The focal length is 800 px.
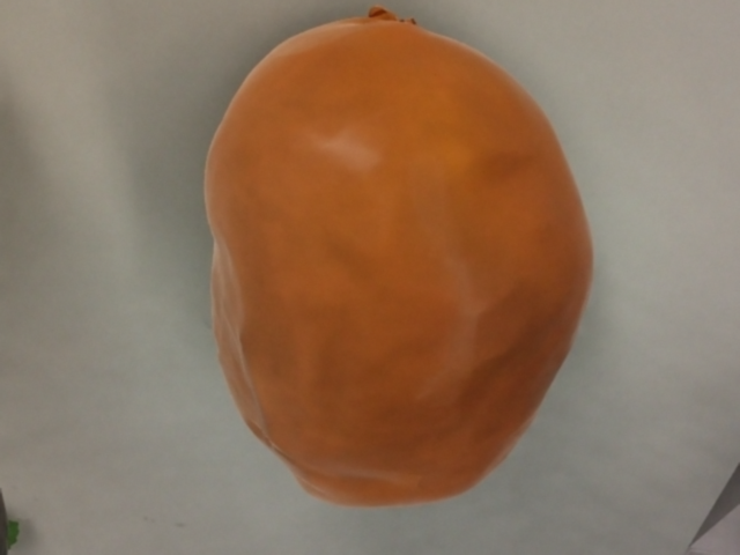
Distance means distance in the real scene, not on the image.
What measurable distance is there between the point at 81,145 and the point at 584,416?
0.467 ft

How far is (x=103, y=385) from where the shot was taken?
20.1 centimetres

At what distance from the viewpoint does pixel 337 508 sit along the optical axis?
0.793ft

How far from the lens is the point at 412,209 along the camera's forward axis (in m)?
0.103

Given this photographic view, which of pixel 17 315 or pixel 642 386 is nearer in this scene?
pixel 17 315

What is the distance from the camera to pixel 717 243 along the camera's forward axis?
6.77 inches

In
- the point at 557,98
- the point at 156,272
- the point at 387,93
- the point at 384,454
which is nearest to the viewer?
the point at 387,93

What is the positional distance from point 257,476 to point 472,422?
0.399 feet

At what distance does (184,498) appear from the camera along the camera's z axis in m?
0.237

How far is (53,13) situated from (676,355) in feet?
0.515

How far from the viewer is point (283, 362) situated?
0.117m

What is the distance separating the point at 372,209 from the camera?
0.340 ft

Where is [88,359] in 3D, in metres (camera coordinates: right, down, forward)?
(-0.068, 0.020, 0.194)

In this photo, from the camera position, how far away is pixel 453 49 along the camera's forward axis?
4.43 inches

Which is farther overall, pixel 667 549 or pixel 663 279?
pixel 667 549

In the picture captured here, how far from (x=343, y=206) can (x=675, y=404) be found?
142 millimetres

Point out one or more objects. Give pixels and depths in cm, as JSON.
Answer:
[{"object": "orange-brown potato", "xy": [417, 206], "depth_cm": 10.3}]

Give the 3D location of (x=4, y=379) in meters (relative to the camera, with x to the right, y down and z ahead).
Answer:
(-0.091, 0.025, 0.199)
